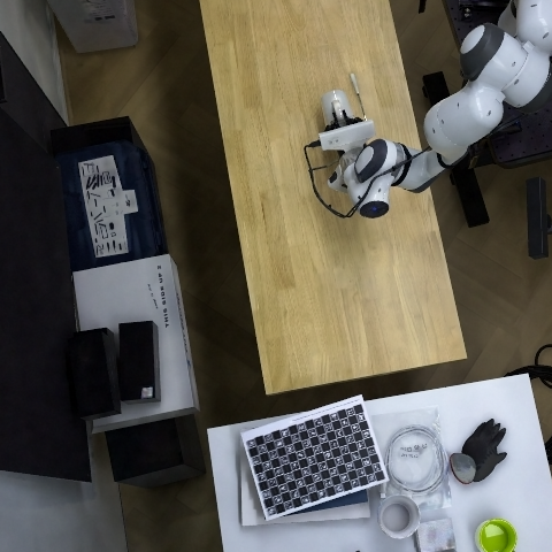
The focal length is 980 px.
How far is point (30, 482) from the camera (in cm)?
218.1
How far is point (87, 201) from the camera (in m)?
2.785
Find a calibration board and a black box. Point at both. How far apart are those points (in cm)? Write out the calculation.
Calibration board: pixel (314, 468), depth: about 227.5 cm
Black box: pixel (159, 454), depth: about 265.0 cm
Difference in the image plane: about 44.0 cm
Depth difference = 265.0 - 227.5 = 37.5 cm
Straight-line distance = sqrt(difference in the image plane^2 + depth difference^2) = sqrt(44.0^2 + 37.5^2) = 57.8 cm
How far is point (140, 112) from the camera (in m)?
3.367
